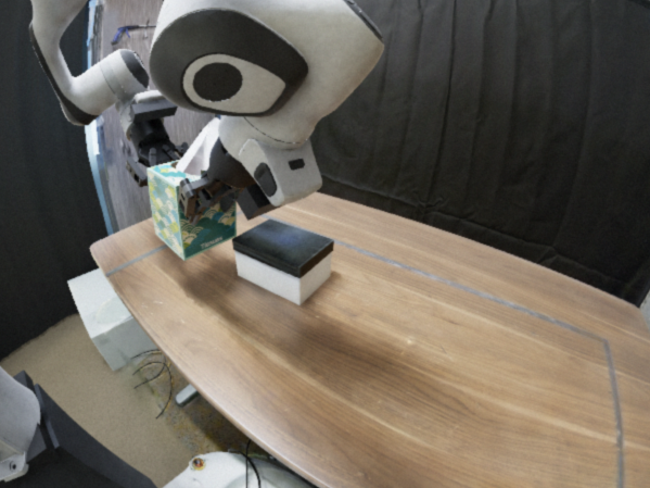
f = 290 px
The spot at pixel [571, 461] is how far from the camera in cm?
20.5 cm
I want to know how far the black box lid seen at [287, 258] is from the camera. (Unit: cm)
47.9 cm
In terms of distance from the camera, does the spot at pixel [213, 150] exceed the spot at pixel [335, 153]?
No
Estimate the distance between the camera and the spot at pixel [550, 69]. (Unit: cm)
45.0 cm
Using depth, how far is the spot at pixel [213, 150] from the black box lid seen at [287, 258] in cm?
23.5 cm
